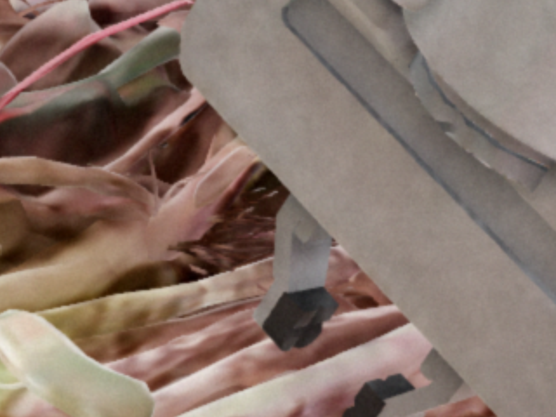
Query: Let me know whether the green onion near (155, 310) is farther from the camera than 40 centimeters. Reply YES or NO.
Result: YES
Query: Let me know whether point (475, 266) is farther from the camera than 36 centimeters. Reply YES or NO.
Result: YES
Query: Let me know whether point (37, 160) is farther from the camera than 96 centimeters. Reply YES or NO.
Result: NO
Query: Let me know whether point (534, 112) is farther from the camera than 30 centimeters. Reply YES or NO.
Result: YES
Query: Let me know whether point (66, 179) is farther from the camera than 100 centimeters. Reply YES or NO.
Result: NO
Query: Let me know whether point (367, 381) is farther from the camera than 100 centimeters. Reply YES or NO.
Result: NO
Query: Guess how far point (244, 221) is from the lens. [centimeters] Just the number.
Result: 75.1
